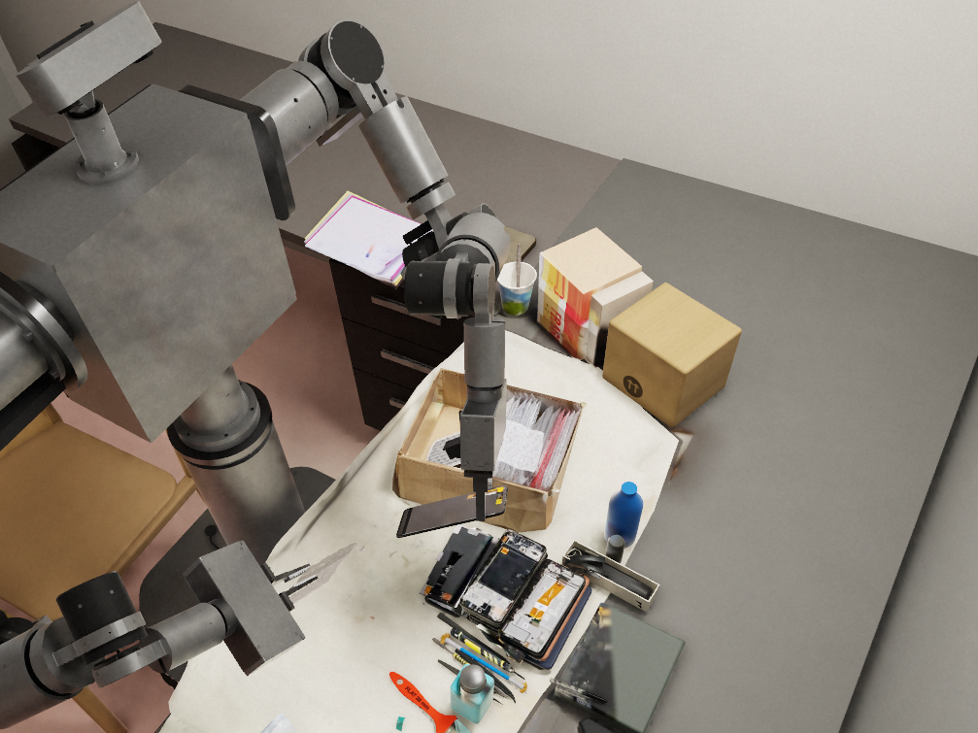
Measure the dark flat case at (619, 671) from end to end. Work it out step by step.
Physical span ≈ 16.5 cm
Edge pixels: (596, 718), (644, 621)
Span in pixels = √((644 − 596)² + (718 − 621)²) = 108 px
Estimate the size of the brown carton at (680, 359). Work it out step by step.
Physical span ≈ 24.2 cm
Edge pixels: (618, 314), (721, 389)
Span in pixels = √((721 − 618)² + (389 − 314)²) = 127 px
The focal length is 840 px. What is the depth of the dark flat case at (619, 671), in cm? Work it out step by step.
Distance = focal length × physical span ÷ span in pixels = 840 × 16.5 ÷ 108 = 128.3 cm
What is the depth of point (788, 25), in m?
1.630
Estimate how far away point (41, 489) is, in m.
1.912
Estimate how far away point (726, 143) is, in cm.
187.2
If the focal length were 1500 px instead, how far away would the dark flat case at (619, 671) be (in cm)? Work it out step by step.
Distance = focal length × physical span ÷ span in pixels = 1500 × 16.5 ÷ 108 = 229.2 cm
